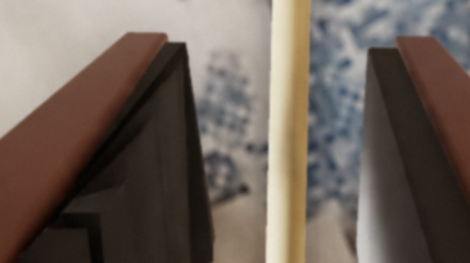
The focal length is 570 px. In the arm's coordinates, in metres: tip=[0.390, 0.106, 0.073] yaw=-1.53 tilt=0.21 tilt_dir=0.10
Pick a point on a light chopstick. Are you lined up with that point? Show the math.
Light chopstick: pixel (284, 181)
Going straight down, the gripper lands at: (285, 129)
Offset right in the image ≈ 0.000 m
Offset up in the image ≈ -0.007 m
Image right, in the arm's axes = (cos(yaw), sin(yaw)) = (cos(-1.53), sin(-1.53)) = (0.041, -0.999)
Image up, in the arm's axes = (-sin(yaw), cos(yaw)) = (0.999, 0.041)
Move = offset right · image right + offset up · image up = 0.000 · (0.041, -0.999) + (-0.007) · (0.999, 0.041) = (-0.007, 0.000) m
Goal = tip + move = (0.390, 0.106) + (-0.007, 0.000) = (0.383, 0.106) m
Length of the move = √((-0.007)² + 0.000²) = 0.007 m
Lined up (within 0.02 m)? 0.007 < 0.02, so yes
